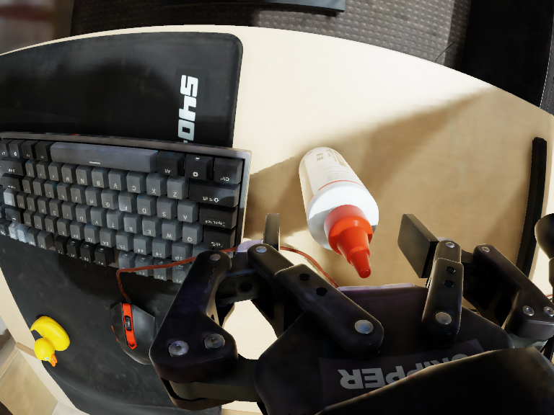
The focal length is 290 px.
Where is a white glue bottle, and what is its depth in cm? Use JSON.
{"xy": [334, 175], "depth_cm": 16.6}
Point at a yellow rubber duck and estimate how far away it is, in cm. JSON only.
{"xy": [59, 337], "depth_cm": 34.1}
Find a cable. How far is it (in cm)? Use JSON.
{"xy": [192, 258], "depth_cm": 22.2}
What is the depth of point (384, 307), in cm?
8.5
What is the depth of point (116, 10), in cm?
77.9
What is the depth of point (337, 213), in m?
0.143
